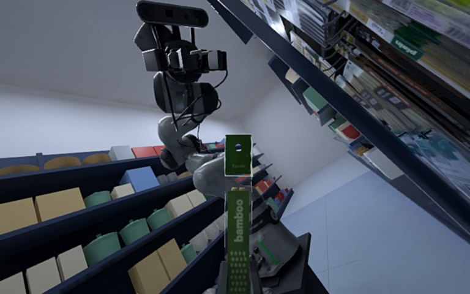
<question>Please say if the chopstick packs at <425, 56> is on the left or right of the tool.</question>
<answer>For the chopstick packs at <425, 56>, it's right.</answer>
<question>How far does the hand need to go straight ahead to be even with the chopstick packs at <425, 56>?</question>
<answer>1.8in in the pointing direction.</answer>
